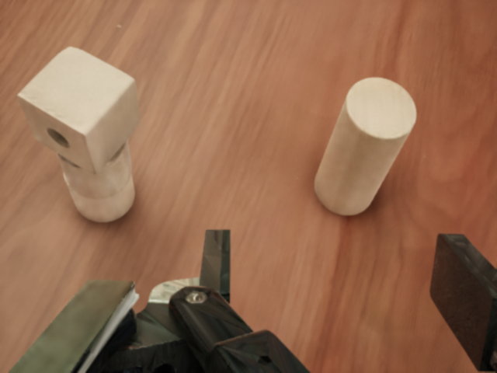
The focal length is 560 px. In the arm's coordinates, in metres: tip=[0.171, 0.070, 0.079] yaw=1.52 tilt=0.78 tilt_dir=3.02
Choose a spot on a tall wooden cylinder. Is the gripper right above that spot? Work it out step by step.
Tall wooden cylinder: pixel (363, 128)
Going straight down, the gripper lands at: (278, 319)
Gap right in the image ≈ 0.027 m
Gap up in the image ≈ 0.067 m
Image right, in the arm's axes = (cos(yaw), sin(yaw)) = (cos(1.52), sin(1.52)) = (0.051, 0.999)
Image up, in the arm's axes = (-sin(yaw), cos(yaw)) = (-0.999, 0.051)
Move = gap right × image right + gap up × image up = 0.027 × (0.051, 0.999) + 0.067 × (-0.999, 0.051) = (-0.066, 0.030) m
Target = tip + move = (0.171, 0.070) + (-0.066, 0.030) = (0.105, 0.100) m
Distance to move = √((-0.066)² + 0.030²) = 0.072 m
Lined up (within 0.02 m)? 0.072 ≥ 0.02, so no
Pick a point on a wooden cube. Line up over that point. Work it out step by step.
Wooden cube: pixel (106, 108)
Going straight down, the gripper lands at: (278, 319)
Gap right in the image ≈ -0.073 m
Gap up in the image ≈ 0.049 m
Image right, in the arm's axes = (cos(yaw), sin(yaw)) = (cos(1.52), sin(1.52)) = (0.051, 0.999)
Image up, in the arm's axes = (-sin(yaw), cos(yaw)) = (-0.999, 0.051)
Move = gap right × image right + gap up × image up = -0.073 × (0.051, 0.999) + 0.049 × (-0.999, 0.051) = (-0.053, -0.070) m
Target = tip + move = (0.171, 0.070) + (-0.053, -0.070) = (0.118, 0.000) m
Distance to move = √((-0.053)² + (-0.070)²) = 0.088 m
Already lined up (within 0.02 m)? 0.088 ≥ 0.02, so no
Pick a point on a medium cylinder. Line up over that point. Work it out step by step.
Medium cylinder: pixel (121, 169)
Going straight down, the gripper lands at: (278, 319)
Gap right in the image ≈ -0.072 m
Gap up in the image ≈ 0.048 m
Image right, in the arm's axes = (cos(yaw), sin(yaw)) = (cos(1.52), sin(1.52)) = (0.051, 0.999)
Image up, in the arm's axes = (-sin(yaw), cos(yaw)) = (-0.999, 0.051)
Move = gap right × image right + gap up × image up = -0.072 × (0.051, 0.999) + 0.048 × (-0.999, 0.051) = (-0.052, -0.069) m
Target = tip + move = (0.171, 0.070) + (-0.052, -0.069) = (0.119, 0.001) m
Distance to move = √((-0.052)² + (-0.069)²) = 0.086 m
Already lined up (within 0.02 m)? 0.086 ≥ 0.02, so no
